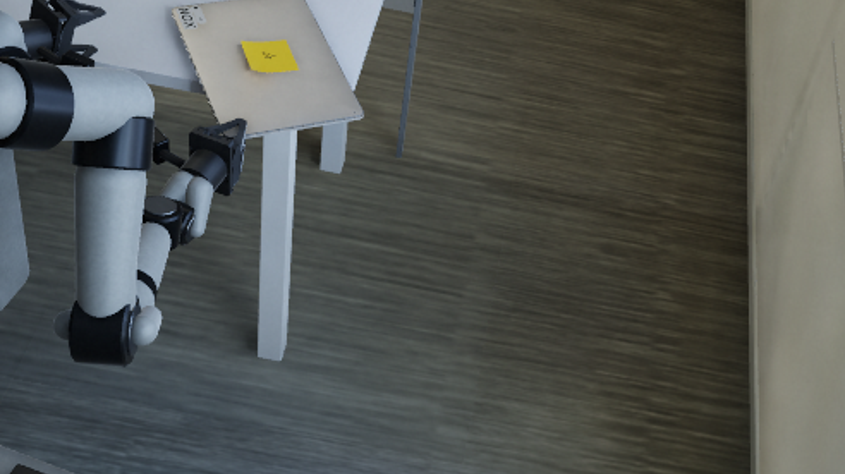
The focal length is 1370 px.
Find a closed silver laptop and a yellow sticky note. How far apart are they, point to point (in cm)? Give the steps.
Closed silver laptop: pixel (272, 112), depth ≈ 206.7 cm
Yellow sticky note: pixel (263, 57), depth ≈ 215.2 cm
Gap across the image ≈ 9.7 cm
Depth gap = 215.2 − 206.7 = 8.5 cm
Straight-line distance = √(gap across the image² + depth gap²) = √(9.7² + 8.5²) = 12.9 cm
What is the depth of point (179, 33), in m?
2.189
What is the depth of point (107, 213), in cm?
154.0
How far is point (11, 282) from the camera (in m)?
1.686
